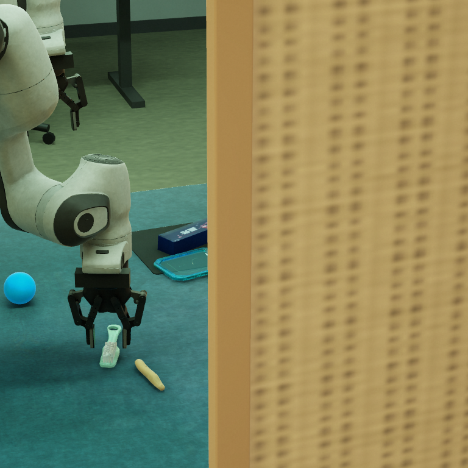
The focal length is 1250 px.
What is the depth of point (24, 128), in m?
1.893
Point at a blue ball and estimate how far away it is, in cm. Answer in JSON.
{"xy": [19, 281], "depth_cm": 238.1}
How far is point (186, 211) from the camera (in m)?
2.874
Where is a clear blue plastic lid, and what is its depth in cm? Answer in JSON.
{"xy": [187, 271], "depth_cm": 253.2}
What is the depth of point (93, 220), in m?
2.001
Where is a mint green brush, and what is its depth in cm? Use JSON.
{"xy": [109, 349], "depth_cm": 218.4}
